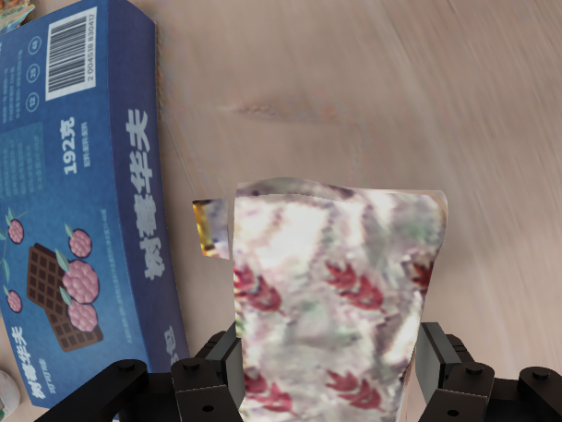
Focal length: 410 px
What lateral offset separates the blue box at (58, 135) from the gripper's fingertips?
Relative to the jaws, the side-to-side position of the blue box at (58, 135) is 12.9 centimetres to the left.
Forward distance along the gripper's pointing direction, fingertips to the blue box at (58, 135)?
The along-axis distance from the fingertips to the blue box at (58, 135) works out to 1.7 centimetres.
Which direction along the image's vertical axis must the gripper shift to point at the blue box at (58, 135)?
Going by the hand-eye camera, the hand must shift toward the blue box at (58, 135) up.
